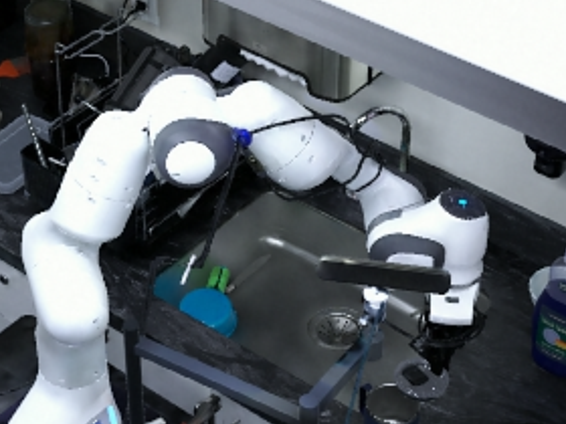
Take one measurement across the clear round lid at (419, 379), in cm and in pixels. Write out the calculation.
Physical size ≈ 8.7 cm
Edges: (394, 379), (448, 379)
Size in pixels = 448 − 394 = 54 px
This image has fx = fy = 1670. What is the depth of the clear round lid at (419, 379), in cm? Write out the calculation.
Distance from the camera = focal length × physical size / size in pixels = 1670 × 8.7 / 54 = 269.1 cm
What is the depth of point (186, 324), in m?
3.04
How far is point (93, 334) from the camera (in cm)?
248.6
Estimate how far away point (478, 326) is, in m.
2.60
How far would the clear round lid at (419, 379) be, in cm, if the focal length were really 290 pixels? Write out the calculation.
Distance from the camera = focal length × physical size / size in pixels = 290 × 8.7 / 54 = 46.7 cm
